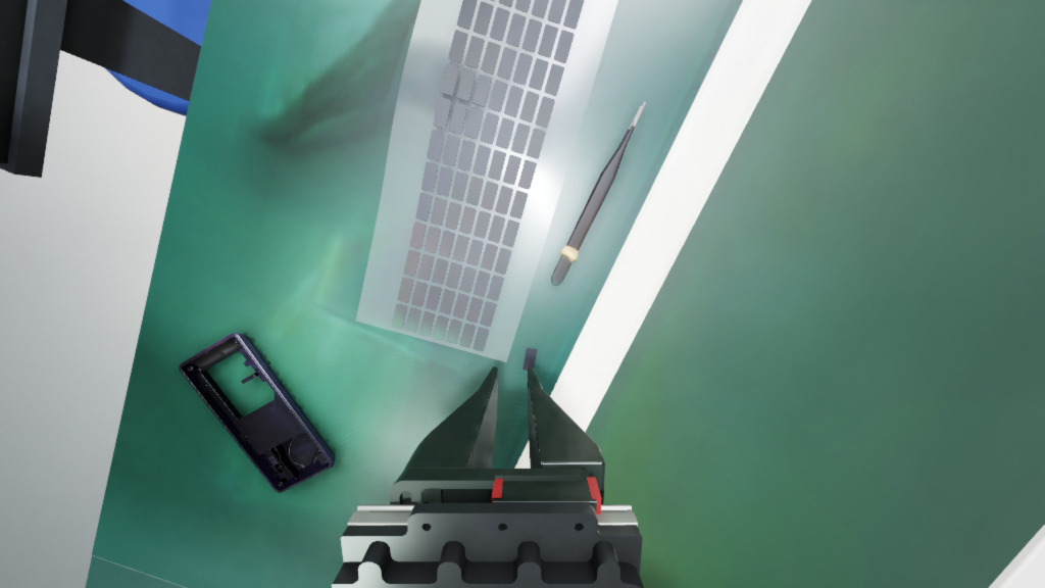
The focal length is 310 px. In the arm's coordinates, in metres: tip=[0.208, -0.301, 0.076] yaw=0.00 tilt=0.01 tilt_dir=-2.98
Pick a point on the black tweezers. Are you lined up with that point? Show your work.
Black tweezers: pixel (595, 198)
Spot straight below the gripper: (516, 350)
Offset right in the image ≈ 0.053 m
Offset up in the image ≈ 0.110 m
Image right, in the arm's axes = (cos(yaw), sin(yaw)) = (cos(0.00), sin(0.00)) = (1.000, 0.000)
Image up, in the arm's axes = (-sin(yaw), cos(yaw)) = (0.000, 1.000)
Move = offset right · image right + offset up · image up = 0.053 · (1.000, 0.000) + 0.110 · (0.000, 1.000) = (0.053, 0.110) m
Target = tip + move = (0.208, -0.301) + (0.053, 0.110) = (0.261, -0.191) m
Distance to move = √(0.053² + 0.110²) = 0.122 m
Lined up (within 0.02 m)? 0.122 ≥ 0.02, so no
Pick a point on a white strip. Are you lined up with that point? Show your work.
White strip: pixel (675, 214)
Spot straight below the gripper: (516, 350)
Offset right in the image ≈ 0.111 m
Offset up in the image ≈ 0.100 m
Image right, in the arm's axes = (cos(yaw), sin(yaw)) = (cos(0.00), sin(0.00)) = (1.000, 0.000)
Image up, in the arm's axes = (-sin(yaw), cos(yaw)) = (0.000, 1.000)
Move = offset right · image right + offset up · image up = 0.111 · (1.000, 0.000) + 0.100 · (0.000, 1.000) = (0.111, 0.100) m
Target = tip + move = (0.208, -0.301) + (0.111, 0.100) = (0.319, -0.201) m
Distance to move = √(0.111² + 0.100²) = 0.149 m
Lined up (within 0.02 m)? 0.149 ≥ 0.02, so no
